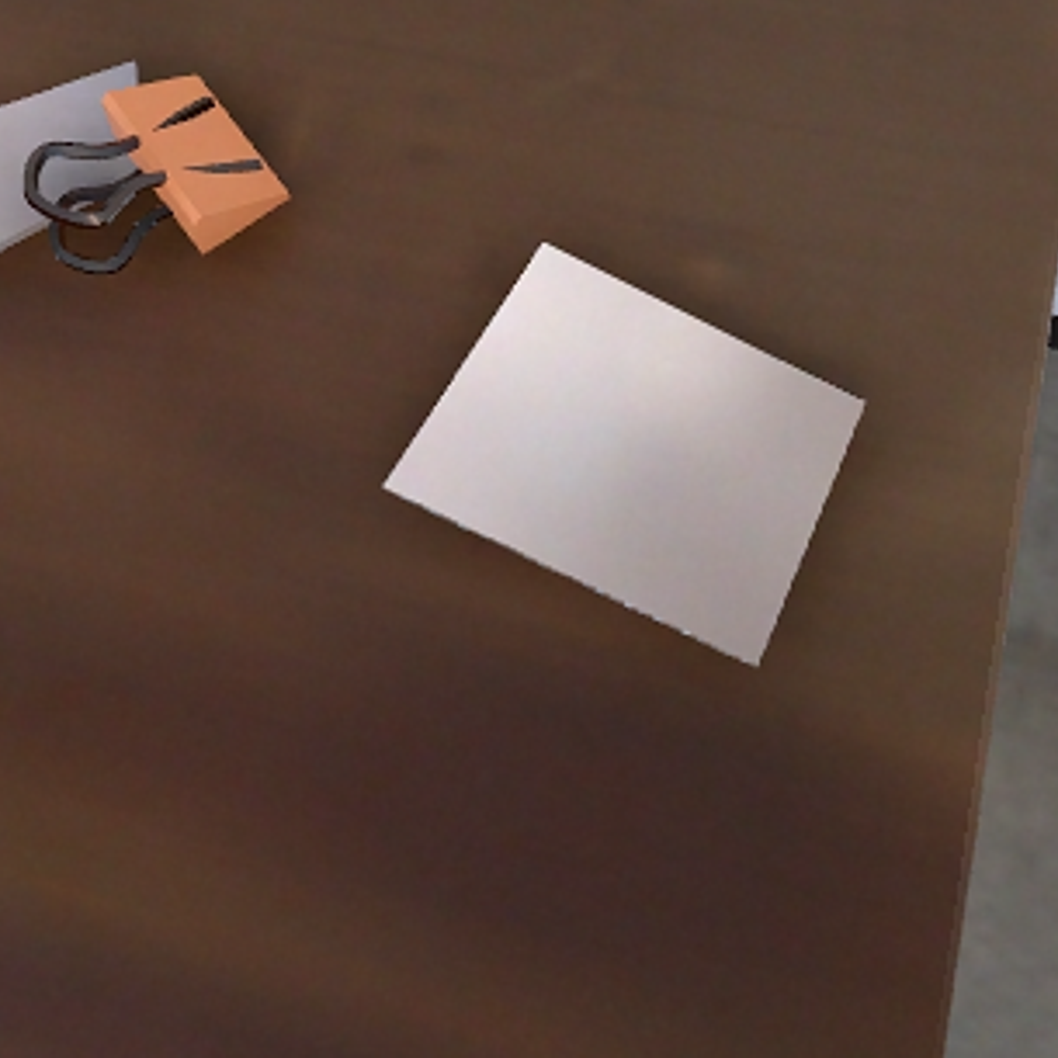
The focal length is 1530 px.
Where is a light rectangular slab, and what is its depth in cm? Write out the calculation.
Pixel: (549, 411)
Opposite edges: (461, 365), (811, 533)
Apparent span = √((811 - 461)² + (533 - 365)²) = 388 px
Real span ≈ 3.9 cm
Depth = focal length × real span / apparent span = 1530 × 3.9 / 388 = 15.4 cm
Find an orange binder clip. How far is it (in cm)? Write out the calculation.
Pixel: (223, 182)
Opposite edges: (52, 242), (233, 121)
Apparent span = √((233 - 52)² + (242 - 121)²) = 218 px
Real span ≈ 2.5 cm
Depth = focal length × real span / apparent span = 1530 × 2.5 / 218 = 17.5 cm
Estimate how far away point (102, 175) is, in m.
0.179
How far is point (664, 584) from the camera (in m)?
0.152
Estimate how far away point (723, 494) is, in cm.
15.5
